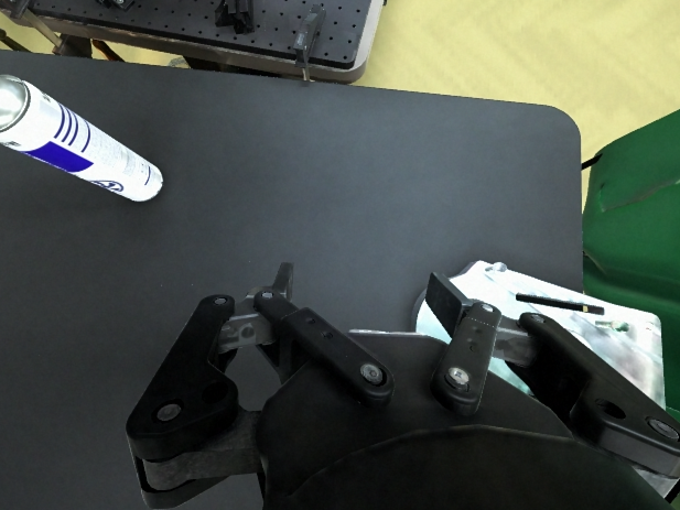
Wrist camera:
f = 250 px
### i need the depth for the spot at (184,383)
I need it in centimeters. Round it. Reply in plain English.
I'd say 7 cm.

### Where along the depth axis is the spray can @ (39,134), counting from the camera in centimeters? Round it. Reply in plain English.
It's 21 cm away.

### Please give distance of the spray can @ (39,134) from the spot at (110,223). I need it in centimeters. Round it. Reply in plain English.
Roughly 17 cm in a straight line.

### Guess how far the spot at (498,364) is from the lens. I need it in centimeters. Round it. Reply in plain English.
Depth: 31 cm.

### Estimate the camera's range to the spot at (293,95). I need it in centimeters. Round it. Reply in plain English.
Roughly 38 cm from the viewpoint.

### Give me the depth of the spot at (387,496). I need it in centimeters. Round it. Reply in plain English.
I'd estimate 3 cm.

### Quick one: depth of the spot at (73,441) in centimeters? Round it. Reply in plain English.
The camera is 31 cm from the spot at (73,441).

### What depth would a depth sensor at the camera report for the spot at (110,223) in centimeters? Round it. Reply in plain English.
The spot at (110,223) sits about 35 cm away.

